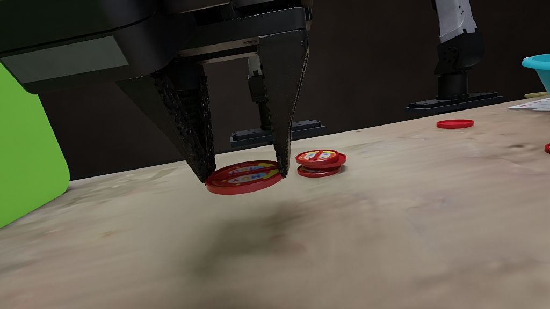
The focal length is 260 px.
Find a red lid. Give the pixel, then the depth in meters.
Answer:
(254, 171), 0.161 meters

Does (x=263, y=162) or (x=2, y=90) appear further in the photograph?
(x=2, y=90)

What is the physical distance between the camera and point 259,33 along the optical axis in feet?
0.35

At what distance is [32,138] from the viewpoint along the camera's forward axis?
0.32m

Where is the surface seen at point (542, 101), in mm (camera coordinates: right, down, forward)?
(534, -107, 509)

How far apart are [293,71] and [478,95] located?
2.341 ft

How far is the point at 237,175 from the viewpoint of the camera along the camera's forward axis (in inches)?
6.28

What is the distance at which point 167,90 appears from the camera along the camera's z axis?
0.429 feet

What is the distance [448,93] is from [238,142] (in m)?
0.52

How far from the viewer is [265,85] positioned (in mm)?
118

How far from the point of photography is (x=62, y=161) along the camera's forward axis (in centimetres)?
36.1

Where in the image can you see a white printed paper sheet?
(534, 105)

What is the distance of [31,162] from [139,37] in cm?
36.7

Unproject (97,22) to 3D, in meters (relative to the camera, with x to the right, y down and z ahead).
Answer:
(-0.038, -0.028, 0.054)

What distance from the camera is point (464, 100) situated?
0.61m

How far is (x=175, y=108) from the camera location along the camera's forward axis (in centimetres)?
13.5

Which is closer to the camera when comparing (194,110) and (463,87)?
(194,110)

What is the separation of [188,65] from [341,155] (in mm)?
201
